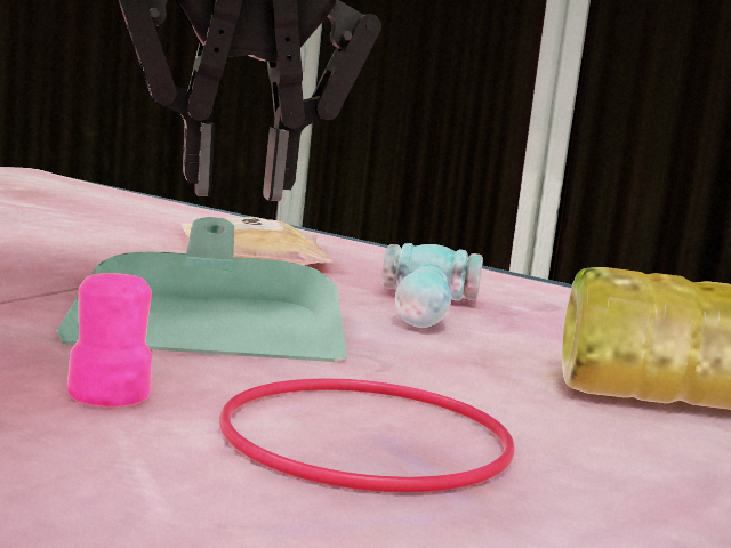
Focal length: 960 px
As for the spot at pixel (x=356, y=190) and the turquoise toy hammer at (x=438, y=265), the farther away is the spot at pixel (x=356, y=190).
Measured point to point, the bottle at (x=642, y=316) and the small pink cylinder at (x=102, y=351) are 24 cm apart.
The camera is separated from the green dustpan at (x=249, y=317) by 54 cm.
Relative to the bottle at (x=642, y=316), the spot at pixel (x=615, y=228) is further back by 78 cm.
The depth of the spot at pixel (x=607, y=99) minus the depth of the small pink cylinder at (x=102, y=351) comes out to 85 cm.
